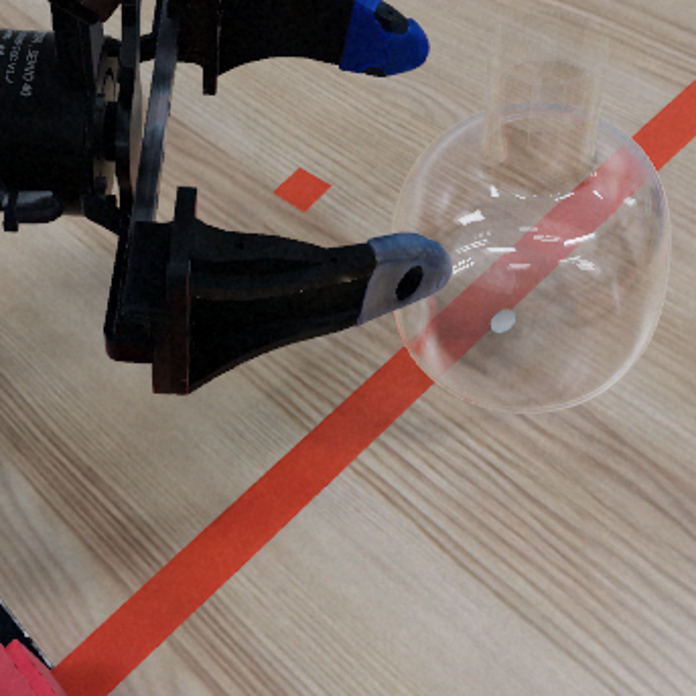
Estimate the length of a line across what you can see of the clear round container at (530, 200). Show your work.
True size ≈ 13.4 cm
Edges: (526, 12), (536, 413)
Size in pixels = √((536 - 526)² + (413 - 12)²) = 401 px
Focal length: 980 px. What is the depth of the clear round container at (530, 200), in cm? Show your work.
Distance from the camera = focal length × true size / size in pixels = 980 × 13.4 / 401 = 32.7 cm
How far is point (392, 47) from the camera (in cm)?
33.4
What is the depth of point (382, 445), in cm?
36.0
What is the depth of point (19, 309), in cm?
42.9
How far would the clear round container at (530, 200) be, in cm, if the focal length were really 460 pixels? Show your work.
Distance from the camera = focal length × true size / size in pixels = 460 × 13.4 / 401 = 15.4 cm
